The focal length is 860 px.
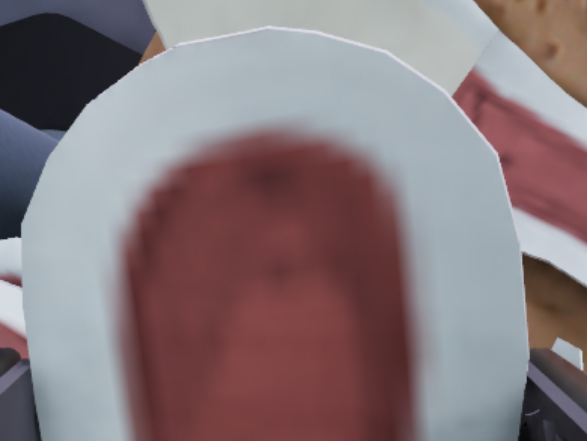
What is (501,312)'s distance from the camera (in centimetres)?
9.0

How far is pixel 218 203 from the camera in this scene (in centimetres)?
9.3

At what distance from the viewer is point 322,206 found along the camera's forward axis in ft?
0.301

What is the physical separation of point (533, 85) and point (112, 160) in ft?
0.685

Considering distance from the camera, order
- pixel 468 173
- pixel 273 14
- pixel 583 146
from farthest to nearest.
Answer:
pixel 583 146 > pixel 273 14 > pixel 468 173

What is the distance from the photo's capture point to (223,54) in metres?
0.091

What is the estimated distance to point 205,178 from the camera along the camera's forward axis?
0.093 metres

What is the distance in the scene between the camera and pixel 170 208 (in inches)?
3.68

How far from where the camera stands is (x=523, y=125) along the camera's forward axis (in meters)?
0.274

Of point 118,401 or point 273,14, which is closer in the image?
point 118,401

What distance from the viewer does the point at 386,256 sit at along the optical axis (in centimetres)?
9.1

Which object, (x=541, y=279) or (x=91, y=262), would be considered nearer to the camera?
(x=91, y=262)

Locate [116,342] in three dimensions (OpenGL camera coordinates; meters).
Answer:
(-0.020, -0.014, -0.096)

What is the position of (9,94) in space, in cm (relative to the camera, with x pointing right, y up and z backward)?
(-33.7, 15.0, -102.2)

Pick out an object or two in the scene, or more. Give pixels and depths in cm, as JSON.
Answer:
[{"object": "insole", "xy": [265, 212], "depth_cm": 9.3}]

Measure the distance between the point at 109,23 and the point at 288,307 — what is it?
101.5 centimetres

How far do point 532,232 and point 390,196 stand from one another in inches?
7.31
